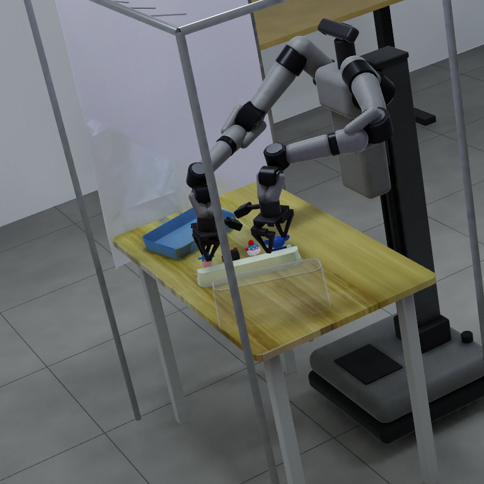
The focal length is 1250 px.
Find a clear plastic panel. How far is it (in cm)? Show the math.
Pixel: (278, 297)
Edge pixels: (277, 264), (288, 318)
Size in the image = √((288 − 277)² + (318 − 264)²) = 55 px
True size ≈ 15.2 cm
Distance = focal length × true size / size in the image = 1250 × 15.2 / 55 = 345.5 cm
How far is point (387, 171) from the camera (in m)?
3.868
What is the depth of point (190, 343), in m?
4.920
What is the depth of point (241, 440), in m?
4.276
